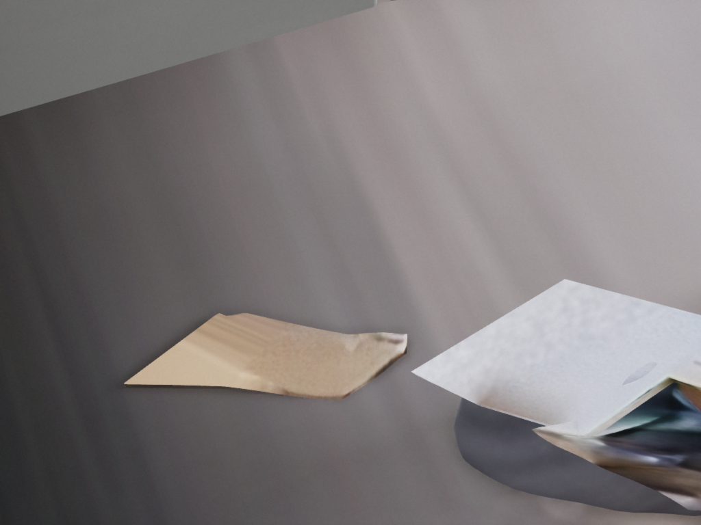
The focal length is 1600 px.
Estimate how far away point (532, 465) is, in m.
1.094
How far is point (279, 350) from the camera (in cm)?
119.6
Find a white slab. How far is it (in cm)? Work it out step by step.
Position in the image: (584, 353)
Edges: (544, 425), (581, 283)
Apparent span = √((581 - 544)² + (425 - 283)²) = 147 px
Actual span ≈ 9.2 cm
Depth = focal length · actual span / apparent span = 1600 · 9.2 / 147 = 100.1 cm
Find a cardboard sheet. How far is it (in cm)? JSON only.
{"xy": [274, 353], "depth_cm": 119.5}
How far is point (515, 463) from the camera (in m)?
1.099
